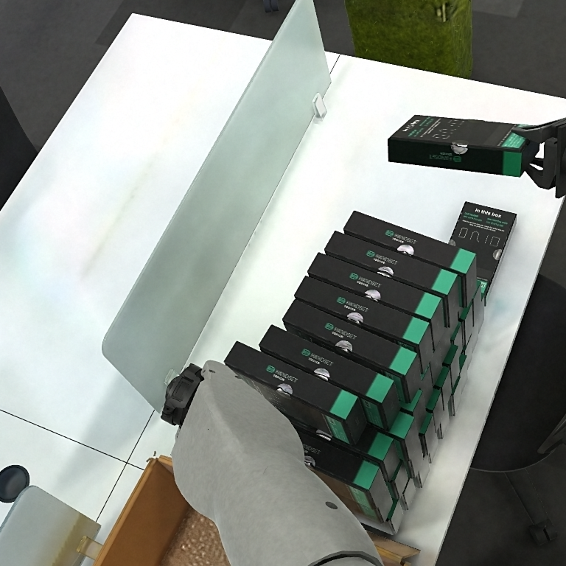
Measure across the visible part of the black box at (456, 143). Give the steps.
Physical span ≈ 21.6 cm
Opposite edges: (389, 137), (537, 152)
Span in pixels = sqrt((537 - 389)^2 + (152 - 137)^2) = 149 px
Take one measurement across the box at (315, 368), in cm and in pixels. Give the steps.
Physical span ≈ 22.1 cm
Opposite edges: (260, 340), (399, 410)
Span in pixels = sqrt((399 - 260)^2 + (410 - 340)^2) = 156 px
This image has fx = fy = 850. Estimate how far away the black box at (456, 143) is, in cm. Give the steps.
Depth = focal length * physical span / span in pixels = 850 * 21.6 / 149 = 123.2 cm
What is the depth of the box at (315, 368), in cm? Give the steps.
Depth = focal length * physical span / span in pixels = 850 * 22.1 / 156 = 120.4 cm
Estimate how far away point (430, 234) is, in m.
1.749
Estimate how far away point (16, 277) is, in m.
1.891
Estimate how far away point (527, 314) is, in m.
1.888
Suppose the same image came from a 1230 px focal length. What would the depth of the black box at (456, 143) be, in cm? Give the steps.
Depth = focal length * physical span / span in pixels = 1230 * 21.6 / 149 = 178.3 cm
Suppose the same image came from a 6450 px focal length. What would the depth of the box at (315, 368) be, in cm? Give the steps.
Depth = focal length * physical span / span in pixels = 6450 * 22.1 / 156 = 913.8 cm
